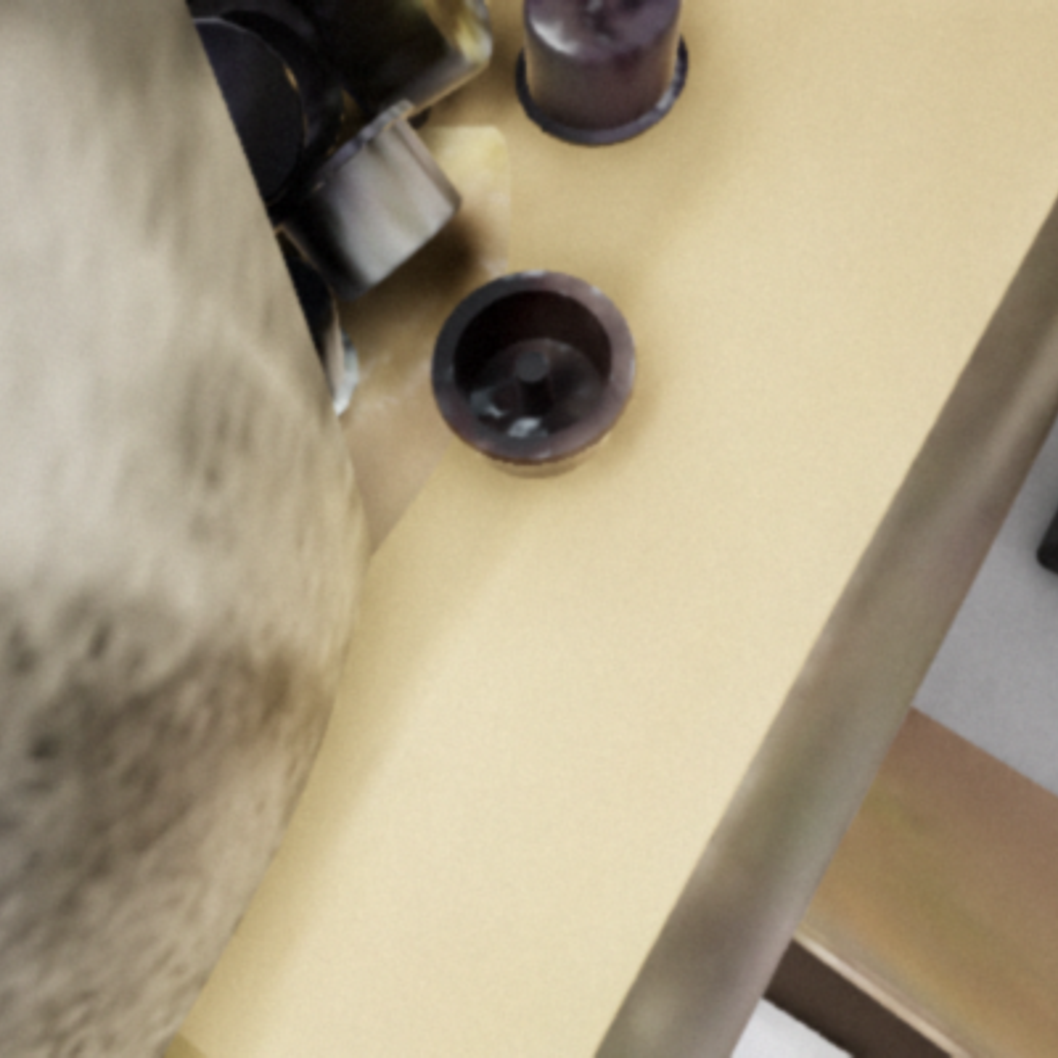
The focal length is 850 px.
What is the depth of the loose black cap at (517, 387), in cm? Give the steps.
Actual span ~ 2.1 cm
Edges: (463, 442), (608, 297)
Span in the image = sqrt((608 - 463)**2 + (442 - 297)**2) = 205 px
Distance from the camera = focal length * actual span / span in the image = 850 * 2.1 / 205 = 8.7 cm
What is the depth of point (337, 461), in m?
0.075
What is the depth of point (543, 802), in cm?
8.6
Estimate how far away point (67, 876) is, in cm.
6.4
